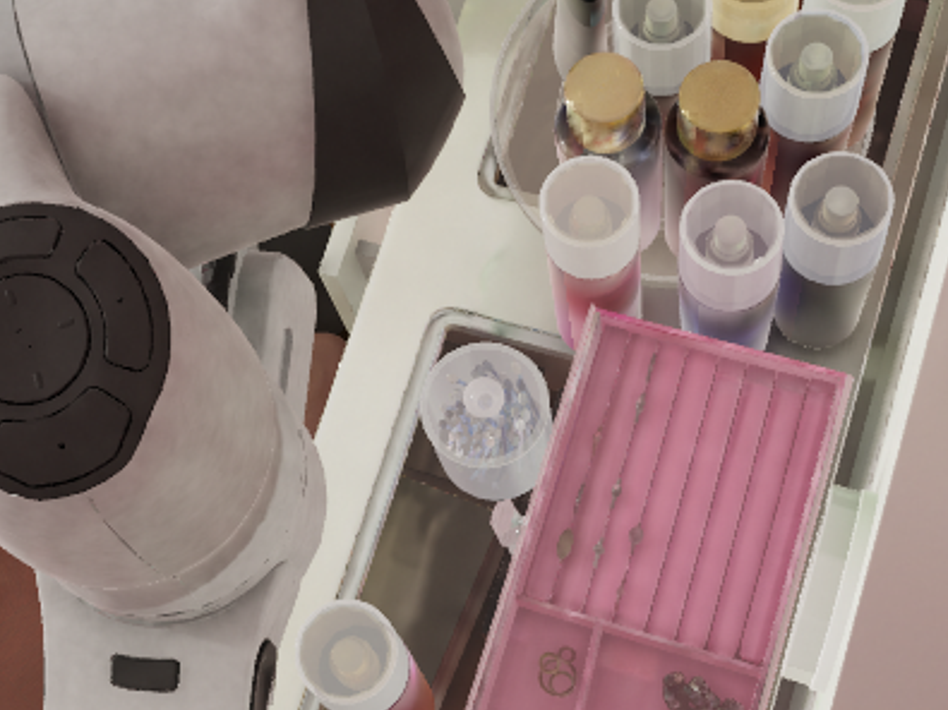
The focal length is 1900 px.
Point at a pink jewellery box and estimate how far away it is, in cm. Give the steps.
Location: (615, 536)
Edges: (492, 520), (793, 600)
Apparent span = sqrt((793 - 492)^2 + (600 - 520)^2) = 311 px
Actual span ≈ 15.4 cm
Depth = focal length * actual span / apparent span = 1900 * 15.4 / 311 = 94.1 cm
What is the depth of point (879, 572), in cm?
37.5
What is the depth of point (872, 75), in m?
1.02
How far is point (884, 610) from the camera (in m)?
0.37
